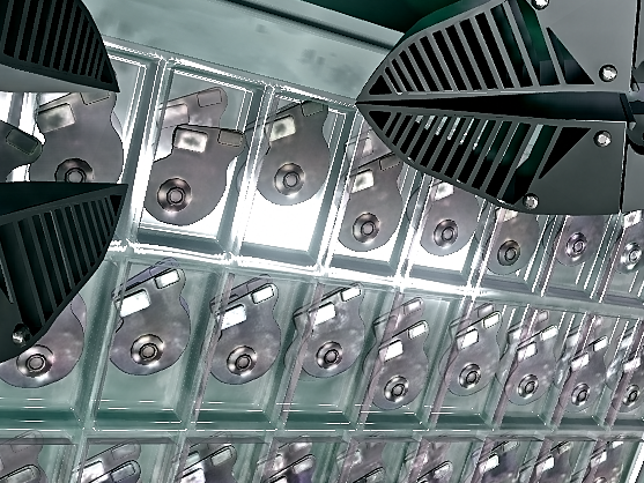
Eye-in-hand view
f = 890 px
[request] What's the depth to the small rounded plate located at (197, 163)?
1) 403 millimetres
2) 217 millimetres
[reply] 2) 217 millimetres
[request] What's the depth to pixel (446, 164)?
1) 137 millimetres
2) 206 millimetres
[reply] 2) 206 millimetres
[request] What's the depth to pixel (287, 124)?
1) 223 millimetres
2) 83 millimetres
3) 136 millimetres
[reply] 1) 223 millimetres
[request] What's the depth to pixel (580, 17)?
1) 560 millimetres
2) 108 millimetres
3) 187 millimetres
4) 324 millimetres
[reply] 3) 187 millimetres
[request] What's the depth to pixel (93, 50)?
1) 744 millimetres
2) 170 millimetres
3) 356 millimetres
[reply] 2) 170 millimetres
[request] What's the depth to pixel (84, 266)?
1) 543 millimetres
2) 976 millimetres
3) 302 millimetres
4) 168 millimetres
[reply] 4) 168 millimetres
